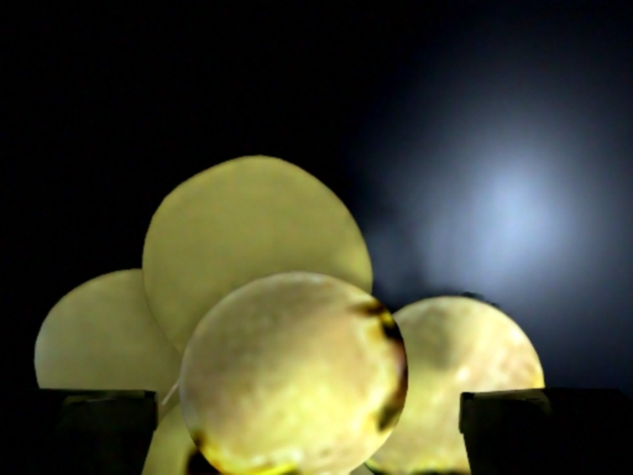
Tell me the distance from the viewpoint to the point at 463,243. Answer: 10.1cm
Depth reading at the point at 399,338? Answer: 9.5cm
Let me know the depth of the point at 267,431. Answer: 9.4cm
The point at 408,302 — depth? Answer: 10.3cm
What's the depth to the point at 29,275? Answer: 9.9cm
